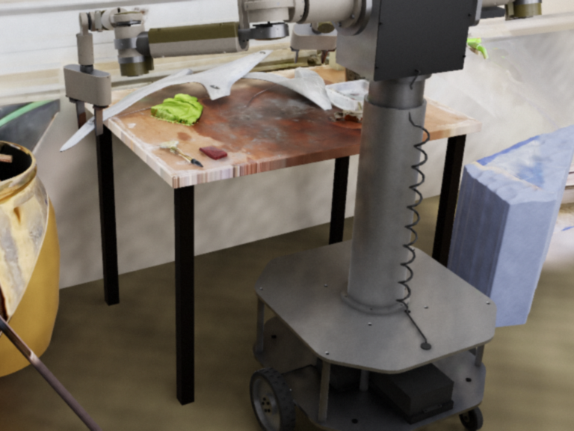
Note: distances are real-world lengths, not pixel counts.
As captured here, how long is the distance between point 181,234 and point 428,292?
0.714m

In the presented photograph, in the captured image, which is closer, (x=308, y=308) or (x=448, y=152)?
(x=308, y=308)

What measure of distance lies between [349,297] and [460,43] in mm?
747

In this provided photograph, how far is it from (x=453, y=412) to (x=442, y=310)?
0.897ft

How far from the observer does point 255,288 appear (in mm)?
2415

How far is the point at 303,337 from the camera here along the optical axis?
7.238ft

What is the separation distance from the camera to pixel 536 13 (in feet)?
7.174

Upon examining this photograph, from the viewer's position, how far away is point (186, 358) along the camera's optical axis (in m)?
2.455

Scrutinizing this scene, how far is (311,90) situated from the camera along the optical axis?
8.886 ft

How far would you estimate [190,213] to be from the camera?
2262mm

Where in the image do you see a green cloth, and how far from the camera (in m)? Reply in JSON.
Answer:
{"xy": [186, 114], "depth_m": 2.518}

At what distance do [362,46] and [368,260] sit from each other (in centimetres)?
58.2

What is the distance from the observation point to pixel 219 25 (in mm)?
1876

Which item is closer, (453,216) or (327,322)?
(327,322)

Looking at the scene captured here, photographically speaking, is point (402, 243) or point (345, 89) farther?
point (345, 89)

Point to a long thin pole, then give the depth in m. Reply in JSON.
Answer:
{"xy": [65, 393], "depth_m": 2.354}

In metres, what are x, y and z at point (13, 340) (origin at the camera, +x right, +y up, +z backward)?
(-0.740, -0.338, -2.352)

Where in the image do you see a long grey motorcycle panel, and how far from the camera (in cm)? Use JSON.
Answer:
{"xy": [216, 80], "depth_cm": 276.7}

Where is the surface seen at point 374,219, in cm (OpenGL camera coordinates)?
(22.6, -1.1, -221.9)

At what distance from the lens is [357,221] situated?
7.430ft
